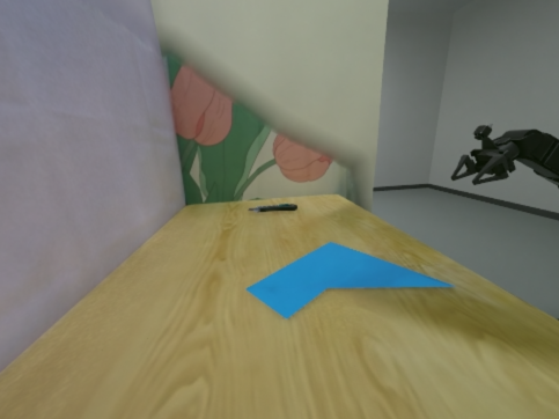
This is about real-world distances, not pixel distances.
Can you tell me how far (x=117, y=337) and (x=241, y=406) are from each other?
0.170 metres

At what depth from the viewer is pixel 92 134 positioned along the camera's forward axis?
386 millimetres

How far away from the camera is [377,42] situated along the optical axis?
744 millimetres

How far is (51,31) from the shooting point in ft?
1.097

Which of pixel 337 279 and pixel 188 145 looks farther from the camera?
pixel 188 145

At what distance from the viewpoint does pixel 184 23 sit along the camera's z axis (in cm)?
67.9

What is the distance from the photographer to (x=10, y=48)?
27.5 centimetres

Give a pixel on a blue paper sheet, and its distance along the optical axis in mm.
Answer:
[320, 263], 374 mm

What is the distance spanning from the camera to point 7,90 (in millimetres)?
264

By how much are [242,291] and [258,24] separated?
787 millimetres

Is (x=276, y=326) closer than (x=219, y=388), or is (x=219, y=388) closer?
(x=219, y=388)

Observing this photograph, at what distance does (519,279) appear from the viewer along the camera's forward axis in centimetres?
144.8

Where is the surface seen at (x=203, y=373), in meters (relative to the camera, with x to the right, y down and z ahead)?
(-0.071, 0.153, 0.207)

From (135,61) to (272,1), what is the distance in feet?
1.471

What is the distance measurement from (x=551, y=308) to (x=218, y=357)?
74.69 inches

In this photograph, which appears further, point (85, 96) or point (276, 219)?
point (276, 219)

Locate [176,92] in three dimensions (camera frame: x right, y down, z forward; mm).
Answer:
(-328, -375, 725)

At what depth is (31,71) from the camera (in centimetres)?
29.7
